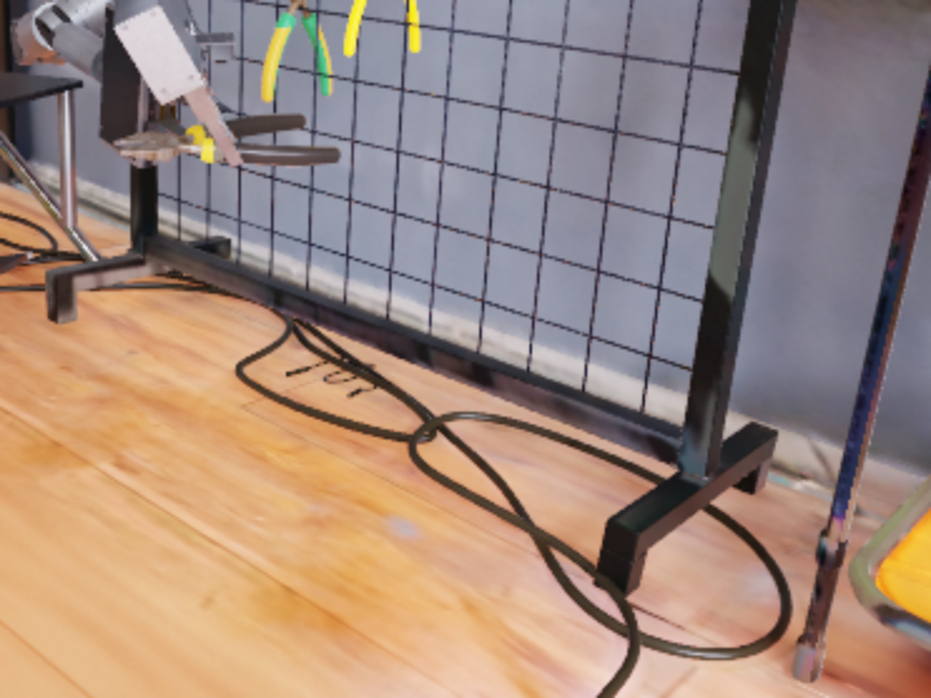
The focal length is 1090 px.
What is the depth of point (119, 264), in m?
1.510
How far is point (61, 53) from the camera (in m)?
1.231
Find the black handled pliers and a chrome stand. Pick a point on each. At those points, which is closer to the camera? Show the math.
Black handled pliers: at (194, 144), depth ≈ 104.5 cm
Chrome stand: at (23, 169), depth ≈ 158.3 cm
Comparison: 104.5 < 158.3
Closer: black handled pliers
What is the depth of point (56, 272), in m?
1.450
